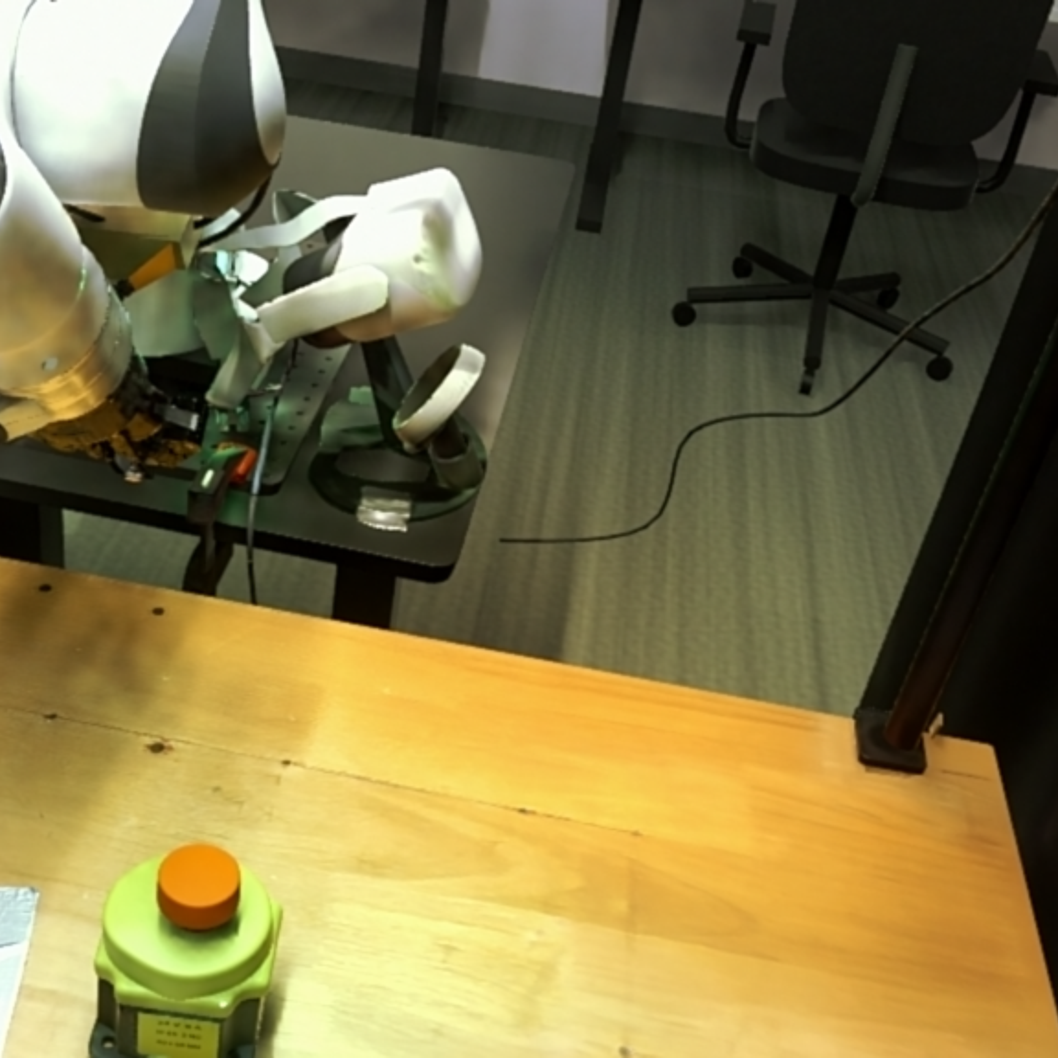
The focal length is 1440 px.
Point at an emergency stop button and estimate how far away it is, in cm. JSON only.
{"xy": [202, 981], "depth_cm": 66.2}
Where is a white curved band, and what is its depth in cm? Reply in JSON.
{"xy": [467, 362], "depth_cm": 106.6}
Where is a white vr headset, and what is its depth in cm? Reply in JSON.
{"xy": [421, 236], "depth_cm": 103.0}
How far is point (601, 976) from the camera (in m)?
0.77
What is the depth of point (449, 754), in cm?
89.1
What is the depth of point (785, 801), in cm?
88.8
